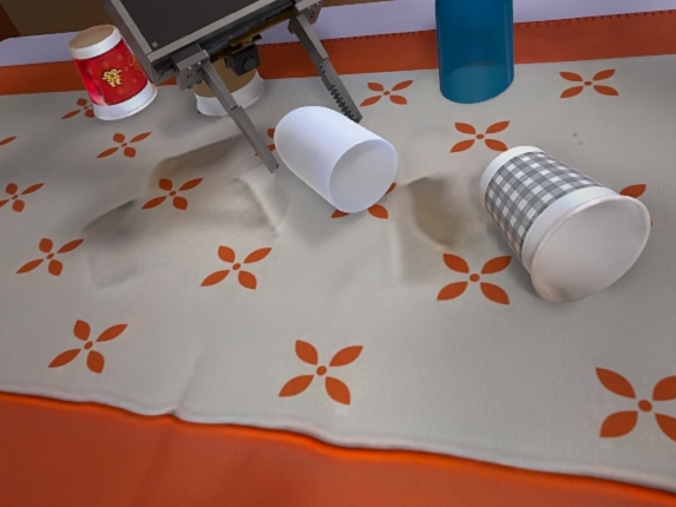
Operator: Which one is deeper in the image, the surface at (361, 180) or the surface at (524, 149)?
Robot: surface at (361, 180)
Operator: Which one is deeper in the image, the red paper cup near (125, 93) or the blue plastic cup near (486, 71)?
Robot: red paper cup
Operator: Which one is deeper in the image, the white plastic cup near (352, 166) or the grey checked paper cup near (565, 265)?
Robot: white plastic cup
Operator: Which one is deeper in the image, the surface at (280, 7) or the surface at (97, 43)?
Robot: surface at (97, 43)
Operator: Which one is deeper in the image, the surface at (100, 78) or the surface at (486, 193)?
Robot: surface at (100, 78)
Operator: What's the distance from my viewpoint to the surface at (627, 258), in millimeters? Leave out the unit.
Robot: 349
